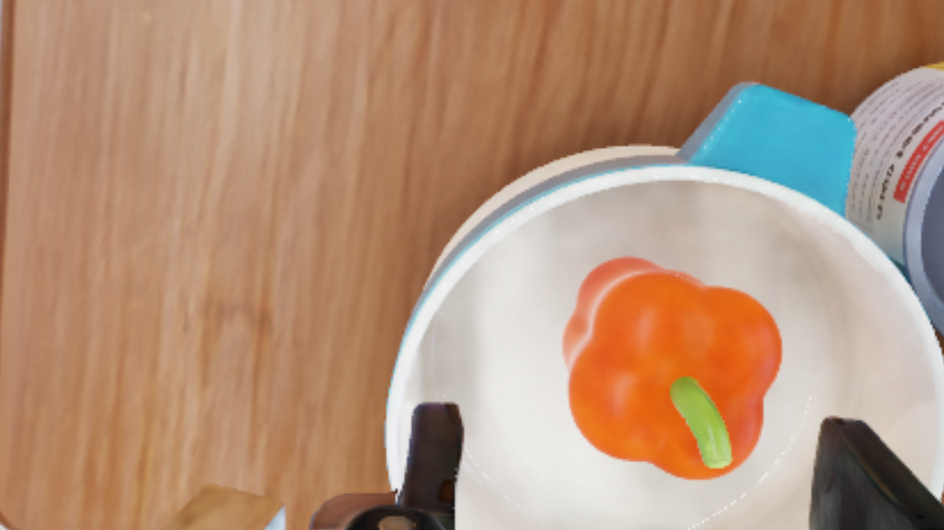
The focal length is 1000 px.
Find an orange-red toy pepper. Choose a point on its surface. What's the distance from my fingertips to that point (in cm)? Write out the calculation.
Where the fingertips would meet: pixel (631, 455), depth ~ 16.8 cm
Orange-red toy pepper: pixel (645, 336), depth ~ 21.8 cm
Ahead = object depth - fingertip depth = 21.8 - 16.8 = 5.0 cm
Right of the fingertips ~ 1.3 cm
Down from the fingertips ~ -1.4 cm
Distance = sqrt(ahead**2 + right**2 + down**2) = sqrt(5.0**2 + 1.3**2 + (-1.4)**2) = 5.4 cm
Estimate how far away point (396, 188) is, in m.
0.27
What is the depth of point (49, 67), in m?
0.27
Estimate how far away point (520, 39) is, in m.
0.26
